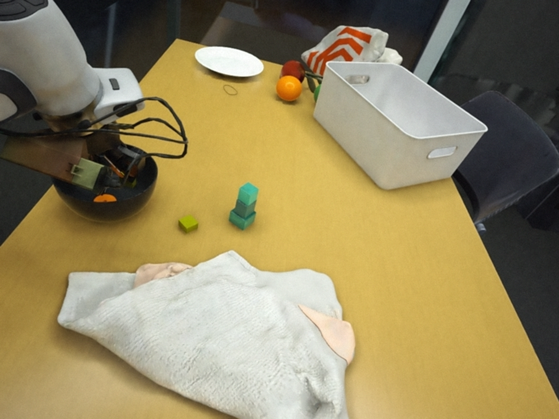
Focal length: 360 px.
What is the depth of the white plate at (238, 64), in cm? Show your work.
Actual size: about 22.5 cm
Opposite edges: (194, 55), (263, 68)
Apparent size = sqrt((263 - 194)^2 + (68 - 55)^2) = 70 px
Depth = focal length * actual size / apparent size = 360 * 22.5 / 70 = 115.7 cm
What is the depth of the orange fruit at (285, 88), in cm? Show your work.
Actual size: about 8.0 cm
Opposite edges: (275, 88), (301, 88)
Apparent size = 301 - 275 = 26 px
Depth = focal length * actual size / apparent size = 360 * 8.0 / 26 = 110.8 cm
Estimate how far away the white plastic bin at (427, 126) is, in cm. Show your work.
Actual size: about 43.8 cm
Opposite edges: (322, 78), (454, 171)
Apparent size = sqrt((454 - 322)^2 + (171 - 78)^2) = 161 px
Depth = focal length * actual size / apparent size = 360 * 43.8 / 161 = 97.9 cm
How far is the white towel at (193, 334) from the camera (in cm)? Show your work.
Actual size: about 31.4 cm
Opposite edges: (83, 334), (321, 334)
Apparent size = 321 - 83 = 238 px
Depth = focal length * actual size / apparent size = 360 * 31.4 / 238 = 47.5 cm
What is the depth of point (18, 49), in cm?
35.3
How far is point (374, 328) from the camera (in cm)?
60.1
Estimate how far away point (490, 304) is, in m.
0.700
